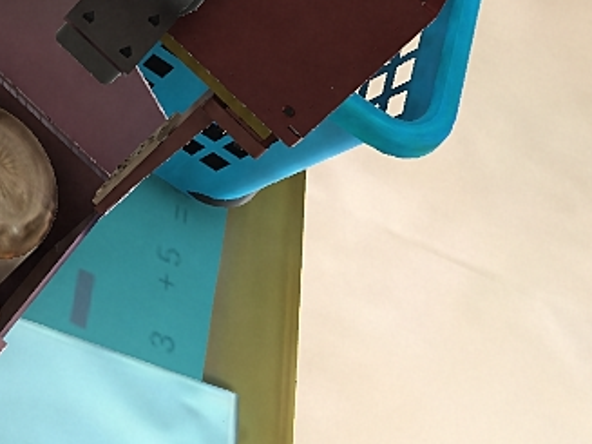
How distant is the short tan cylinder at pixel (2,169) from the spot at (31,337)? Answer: Approx. 0.08 m.
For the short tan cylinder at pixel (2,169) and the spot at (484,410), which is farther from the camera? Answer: The spot at (484,410).
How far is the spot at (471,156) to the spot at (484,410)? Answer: Approx. 0.29 m.
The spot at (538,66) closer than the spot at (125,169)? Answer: No.
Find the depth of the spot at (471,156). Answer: Approx. 2.27 m.
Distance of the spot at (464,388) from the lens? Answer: Approx. 2.10 m.
